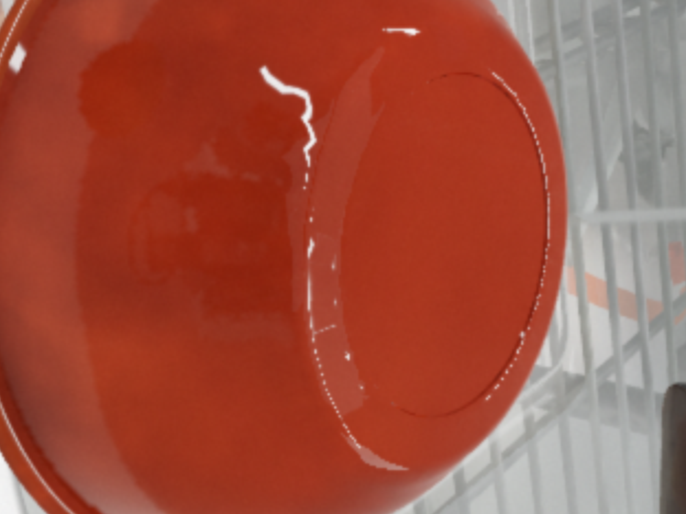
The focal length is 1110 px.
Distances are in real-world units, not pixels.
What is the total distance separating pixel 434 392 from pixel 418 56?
6.5 centimetres

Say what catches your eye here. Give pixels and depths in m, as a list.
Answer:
- red bowl (361, 271): 0.198 m

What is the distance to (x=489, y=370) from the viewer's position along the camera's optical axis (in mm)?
234

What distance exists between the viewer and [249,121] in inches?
7.29

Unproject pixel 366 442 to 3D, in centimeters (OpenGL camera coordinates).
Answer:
(0.4, -3.4, -20.5)

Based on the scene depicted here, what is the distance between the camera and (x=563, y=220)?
250 millimetres

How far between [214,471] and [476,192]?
0.244ft

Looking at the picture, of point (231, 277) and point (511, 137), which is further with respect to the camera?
point (511, 137)

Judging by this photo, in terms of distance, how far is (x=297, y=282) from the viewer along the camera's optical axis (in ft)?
0.61

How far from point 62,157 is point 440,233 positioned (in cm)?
7.3

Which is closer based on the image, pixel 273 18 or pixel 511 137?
pixel 273 18

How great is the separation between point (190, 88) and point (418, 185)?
0.158 feet

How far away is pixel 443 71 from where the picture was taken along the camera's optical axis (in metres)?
0.21

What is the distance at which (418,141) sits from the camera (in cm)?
20.6

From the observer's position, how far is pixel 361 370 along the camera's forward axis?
0.20 metres

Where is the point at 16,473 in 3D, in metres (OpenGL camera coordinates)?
(-0.062, -0.041, -0.207)

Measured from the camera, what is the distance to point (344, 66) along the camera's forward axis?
0.19 m

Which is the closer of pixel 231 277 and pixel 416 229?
pixel 231 277
